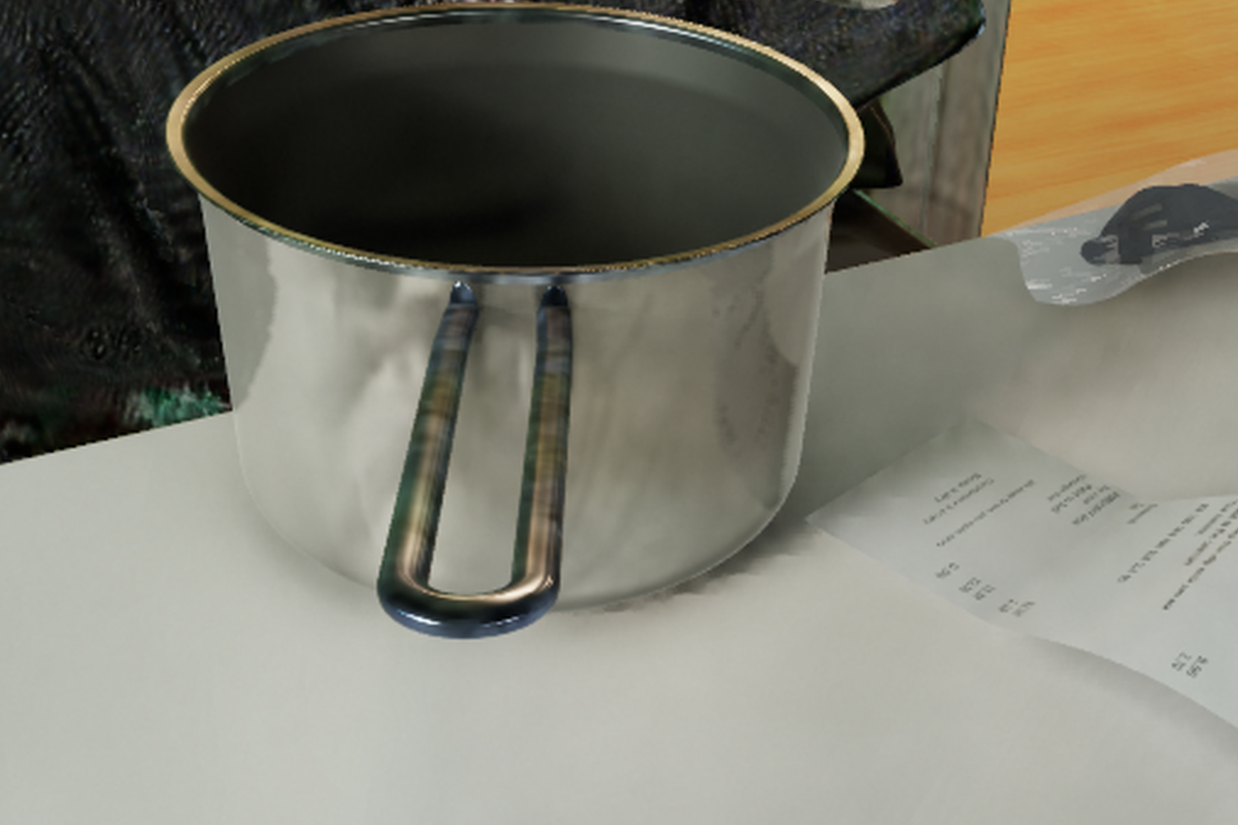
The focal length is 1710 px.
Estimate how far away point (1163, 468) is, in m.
0.506
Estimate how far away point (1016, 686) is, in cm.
41.9
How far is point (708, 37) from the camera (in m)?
0.493
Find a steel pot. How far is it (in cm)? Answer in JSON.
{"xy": [571, 197], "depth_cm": 53.0}
